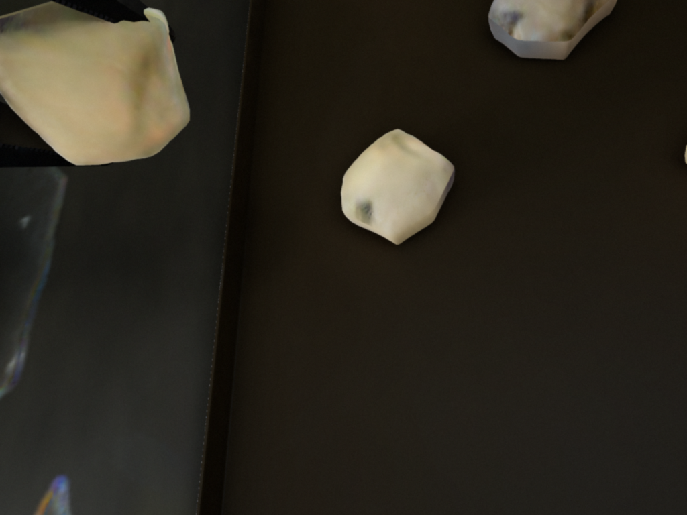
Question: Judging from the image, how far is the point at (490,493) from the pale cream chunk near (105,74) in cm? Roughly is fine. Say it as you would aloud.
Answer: sixteen centimetres

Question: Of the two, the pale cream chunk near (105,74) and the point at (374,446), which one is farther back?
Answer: the point at (374,446)

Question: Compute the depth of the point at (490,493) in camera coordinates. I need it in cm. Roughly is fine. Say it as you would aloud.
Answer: seventeen centimetres

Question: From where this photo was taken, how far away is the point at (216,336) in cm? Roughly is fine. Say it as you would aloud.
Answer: twenty centimetres

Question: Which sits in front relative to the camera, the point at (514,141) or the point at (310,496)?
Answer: the point at (310,496)

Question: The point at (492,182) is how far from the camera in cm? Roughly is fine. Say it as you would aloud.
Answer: twenty-one centimetres

